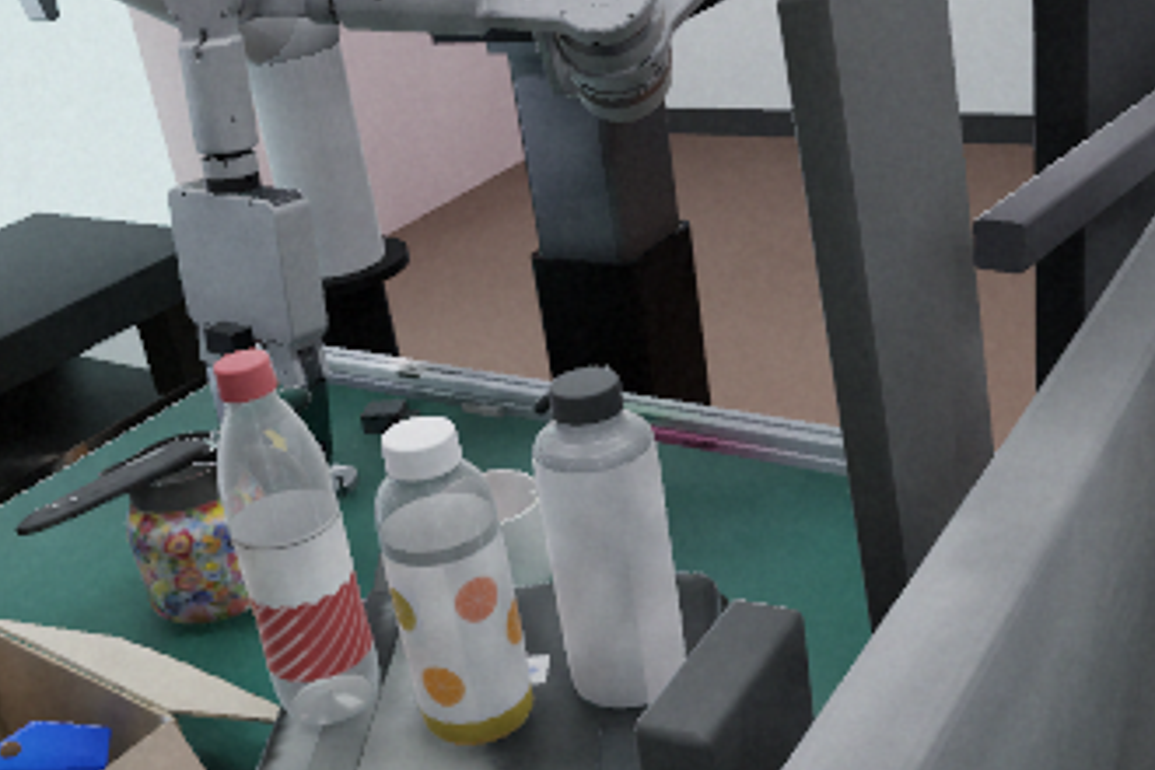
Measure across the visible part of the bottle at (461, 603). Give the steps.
Real size: about 6.5 cm
Edge pixels: (395, 619), (514, 592)
Size in pixels = sqrt((514 - 395)^2 + (619 - 592)^2) = 122 px
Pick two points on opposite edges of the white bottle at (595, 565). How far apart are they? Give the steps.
Real size: about 6.4 cm
Edge pixels: (553, 572), (671, 553)
Size in pixels = sqrt((671 - 553)^2 + (572 - 553)^2) = 120 px
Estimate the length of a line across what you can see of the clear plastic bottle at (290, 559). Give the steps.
Real size: about 6.0 cm
Edge pixels: (241, 573), (346, 544)
Size in pixels = sqrt((346 - 241)^2 + (573 - 544)^2) = 109 px
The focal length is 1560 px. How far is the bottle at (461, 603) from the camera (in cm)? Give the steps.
Distance from the camera = focal length * real size / size in pixels = 1560 * 6.5 / 122 = 83.1 cm
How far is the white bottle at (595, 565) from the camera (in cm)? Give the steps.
Distance from the camera = focal length * real size / size in pixels = 1560 * 6.4 / 120 = 83.2 cm
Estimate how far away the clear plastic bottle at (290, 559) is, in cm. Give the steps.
Distance from the camera = focal length * real size / size in pixels = 1560 * 6.0 / 109 = 85.9 cm
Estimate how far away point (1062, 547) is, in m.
0.415
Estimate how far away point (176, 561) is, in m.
1.238
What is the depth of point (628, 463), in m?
0.791
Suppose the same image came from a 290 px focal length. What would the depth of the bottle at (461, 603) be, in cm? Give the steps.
Distance from the camera = focal length * real size / size in pixels = 290 * 6.5 / 122 = 15.5 cm
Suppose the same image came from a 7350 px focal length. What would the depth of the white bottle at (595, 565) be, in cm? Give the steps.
Distance from the camera = focal length * real size / size in pixels = 7350 * 6.4 / 120 = 392.0 cm
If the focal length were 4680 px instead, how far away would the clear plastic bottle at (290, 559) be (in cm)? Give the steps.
Distance from the camera = focal length * real size / size in pixels = 4680 * 6.0 / 109 = 257.6 cm
